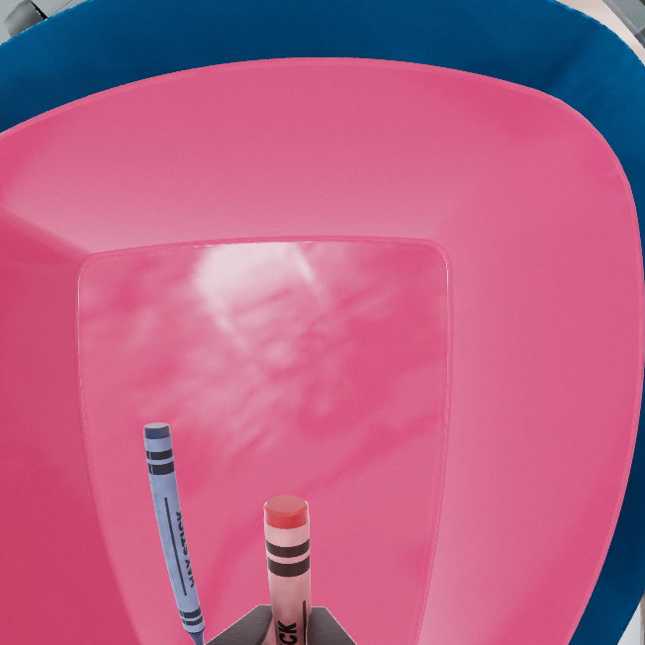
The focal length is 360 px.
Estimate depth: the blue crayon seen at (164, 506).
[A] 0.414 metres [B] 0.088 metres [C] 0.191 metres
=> [B]
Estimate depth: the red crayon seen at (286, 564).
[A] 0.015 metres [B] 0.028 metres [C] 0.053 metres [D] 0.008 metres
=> [C]
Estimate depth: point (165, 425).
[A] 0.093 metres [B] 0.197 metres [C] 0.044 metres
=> [A]
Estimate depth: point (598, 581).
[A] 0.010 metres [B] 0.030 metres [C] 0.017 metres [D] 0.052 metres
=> [D]
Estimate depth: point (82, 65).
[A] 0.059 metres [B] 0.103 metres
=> [A]
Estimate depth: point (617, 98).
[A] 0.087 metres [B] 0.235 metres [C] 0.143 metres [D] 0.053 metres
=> [D]
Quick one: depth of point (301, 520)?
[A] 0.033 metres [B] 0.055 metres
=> [B]
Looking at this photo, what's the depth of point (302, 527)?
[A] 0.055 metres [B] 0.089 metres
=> [A]
